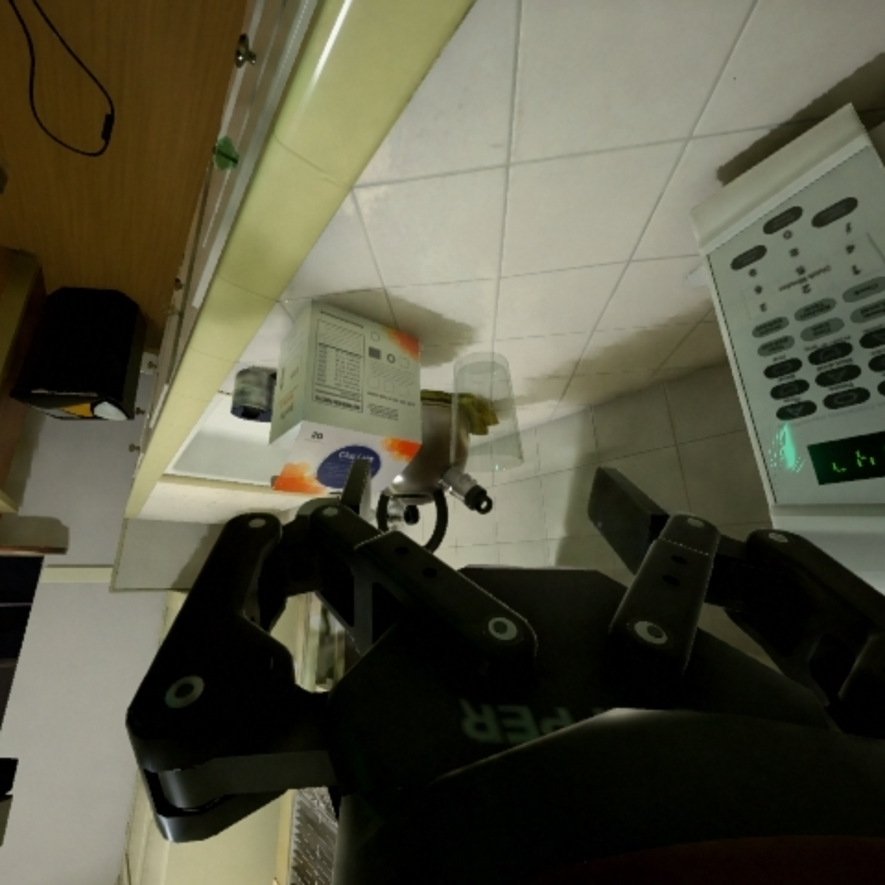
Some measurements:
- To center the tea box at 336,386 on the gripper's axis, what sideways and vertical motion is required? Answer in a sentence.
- You'd move 97 millimeters to the left and 19 millimeters down.
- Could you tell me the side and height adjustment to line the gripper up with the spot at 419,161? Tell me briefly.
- 22 millimeters to the left and 148 millimeters up.
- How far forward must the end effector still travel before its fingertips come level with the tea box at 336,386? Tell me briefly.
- Approximately 231 millimeters.
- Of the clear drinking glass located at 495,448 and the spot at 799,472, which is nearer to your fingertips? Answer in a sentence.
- Closest is the spot at 799,472.
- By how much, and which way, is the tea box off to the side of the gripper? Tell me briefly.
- Estimate: 97 millimeters to the left.
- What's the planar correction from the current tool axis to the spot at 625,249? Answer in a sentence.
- In gripper coordinates, pointing the fingers straight at the spot at 625,249 calls for a shift of 153 millimeters to the right and 100 millimeters up.
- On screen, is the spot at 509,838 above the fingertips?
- No.
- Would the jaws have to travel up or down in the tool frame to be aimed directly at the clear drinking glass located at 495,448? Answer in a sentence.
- It's down.
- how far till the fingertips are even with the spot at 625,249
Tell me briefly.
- 224 millimeters along the approach axis.
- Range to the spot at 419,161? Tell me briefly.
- Close to 269 millimeters.
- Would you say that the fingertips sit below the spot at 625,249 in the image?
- Yes.
